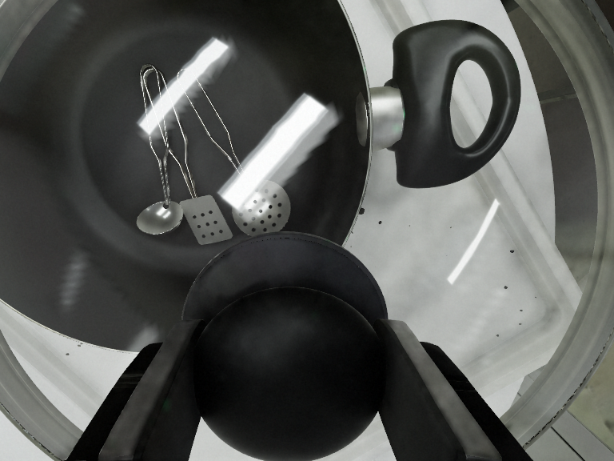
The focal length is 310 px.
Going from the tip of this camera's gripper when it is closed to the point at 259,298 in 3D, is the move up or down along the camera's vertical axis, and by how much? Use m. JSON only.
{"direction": "up", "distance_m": 0.017}

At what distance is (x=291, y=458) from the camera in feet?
0.228

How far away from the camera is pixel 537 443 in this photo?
0.977m

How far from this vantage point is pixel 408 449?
60mm

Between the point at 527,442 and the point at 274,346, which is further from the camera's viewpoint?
the point at 527,442

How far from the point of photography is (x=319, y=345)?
0.062 metres

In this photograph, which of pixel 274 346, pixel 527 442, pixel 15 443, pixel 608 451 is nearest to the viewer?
pixel 274 346

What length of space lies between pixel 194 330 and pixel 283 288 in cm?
2.3

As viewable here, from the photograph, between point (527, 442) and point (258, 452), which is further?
point (527, 442)

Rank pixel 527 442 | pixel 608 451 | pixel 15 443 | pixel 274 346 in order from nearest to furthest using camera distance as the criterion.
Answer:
pixel 274 346 < pixel 527 442 < pixel 15 443 < pixel 608 451

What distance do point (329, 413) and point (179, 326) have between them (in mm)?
38

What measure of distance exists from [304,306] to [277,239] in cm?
2.3

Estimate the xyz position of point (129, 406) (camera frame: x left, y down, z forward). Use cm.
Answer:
(2.9, 2.9, 4.9)

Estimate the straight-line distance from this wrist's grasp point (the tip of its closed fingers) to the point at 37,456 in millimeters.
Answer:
436

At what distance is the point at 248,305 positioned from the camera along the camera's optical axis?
0.064 m

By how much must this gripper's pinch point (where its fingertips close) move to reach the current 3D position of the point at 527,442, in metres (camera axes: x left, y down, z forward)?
(-0.095, 0.057, 0.054)

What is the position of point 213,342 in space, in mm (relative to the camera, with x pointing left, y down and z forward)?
(20, 23, 64)

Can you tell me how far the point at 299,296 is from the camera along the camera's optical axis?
0.065 m

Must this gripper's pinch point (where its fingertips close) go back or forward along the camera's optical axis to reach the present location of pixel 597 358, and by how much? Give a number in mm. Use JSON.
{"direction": "forward", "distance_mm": 44}

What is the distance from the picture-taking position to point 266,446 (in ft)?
0.218

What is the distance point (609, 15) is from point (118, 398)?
55.41 inches

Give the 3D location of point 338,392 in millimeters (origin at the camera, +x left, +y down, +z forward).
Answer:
(-6, 33, 64)

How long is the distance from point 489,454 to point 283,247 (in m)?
0.054

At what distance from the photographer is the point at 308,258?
0.080 meters

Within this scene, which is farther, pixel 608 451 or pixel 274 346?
pixel 608 451

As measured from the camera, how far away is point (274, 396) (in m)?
0.062

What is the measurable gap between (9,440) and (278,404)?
447 millimetres
